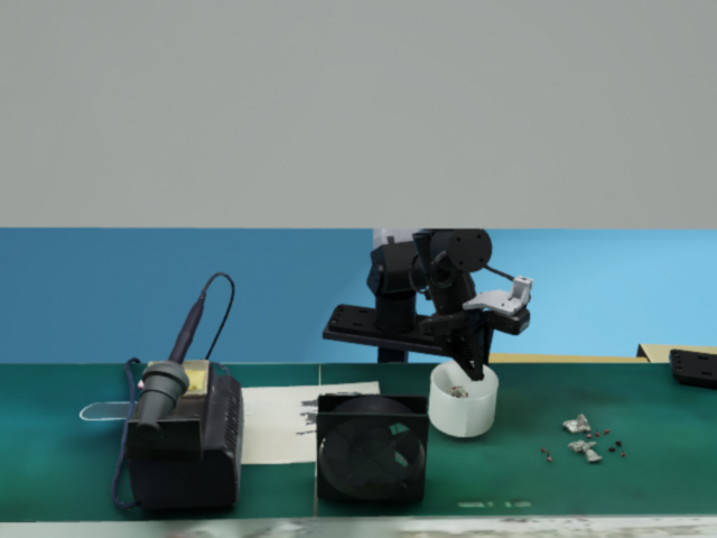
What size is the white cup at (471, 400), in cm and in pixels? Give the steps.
Physical span ≈ 8.2 cm
Opposite edges: (430, 395), (495, 403)
Span in the image = √((495 - 430)² + (403 - 395)²) = 65 px
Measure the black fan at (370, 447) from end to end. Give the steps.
Physical span ≈ 12.4 cm
Opposite edges: (315, 447), (427, 447)
Span in the image = 427 - 315 = 112 px
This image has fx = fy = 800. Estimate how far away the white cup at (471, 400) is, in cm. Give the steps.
Distance = focal length × physical span / span in the image = 800 × 8.2 / 65 = 100.9 cm
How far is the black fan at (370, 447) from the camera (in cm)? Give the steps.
Distance = focal length × physical span / span in the image = 800 × 12.4 / 112 = 88.6 cm
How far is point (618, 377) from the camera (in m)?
1.146
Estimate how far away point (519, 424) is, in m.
1.049
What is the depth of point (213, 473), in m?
0.880
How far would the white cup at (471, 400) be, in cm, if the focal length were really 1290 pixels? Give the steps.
Distance = focal length × physical span / span in the image = 1290 × 8.2 / 65 = 162.7 cm
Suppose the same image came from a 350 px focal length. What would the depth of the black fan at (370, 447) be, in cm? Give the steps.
Distance = focal length × physical span / span in the image = 350 × 12.4 / 112 = 38.8 cm
